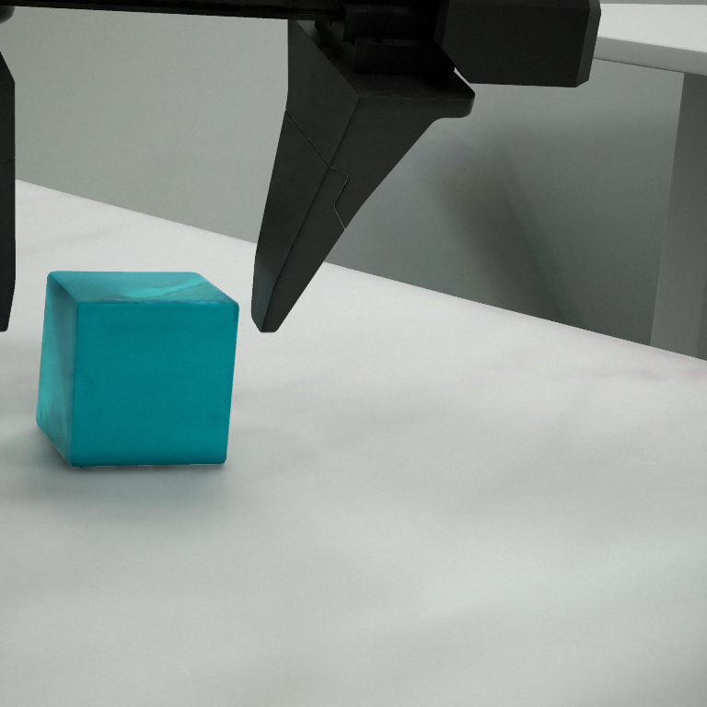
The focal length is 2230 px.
farther target (pixel (134, 62), the teal cube near (110, 405)) - Pixel (134, 62).
more remote of pixel (552, 672) and pixel (359, 427) - Pixel (359, 427).
depth reading for pixel (654, 115) - 239.5 centimeters.
dist pixel (134, 62) to the teal cube near (110, 405) - 146.6 centimeters.
Euclidean pixel (72, 64)–pixel (463, 342) - 128.2 centimeters.
farther from viewpoint pixel (463, 342) vs pixel (590, 686) - Pixel (463, 342).
pixel (72, 64) depth estimate - 190.2 centimeters.
